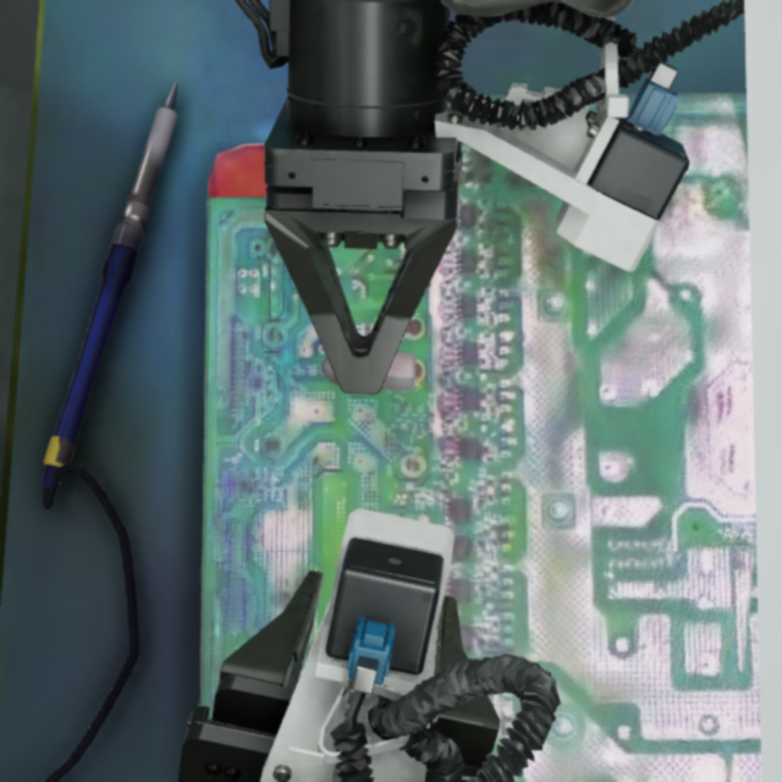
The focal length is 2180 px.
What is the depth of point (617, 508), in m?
0.895
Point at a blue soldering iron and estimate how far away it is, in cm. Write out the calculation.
Pixel: (117, 271)
Endpoints: (45, 487), (177, 91)
Size in the image = √((177 - 45)² + (487 - 91)²) = 417 px
Physical size ≈ 20.0 cm
Depth = focal length · physical size / size in the image = 2180 · 20.0 / 417 = 104.6 cm
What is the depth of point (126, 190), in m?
1.024
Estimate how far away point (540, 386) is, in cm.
90.7
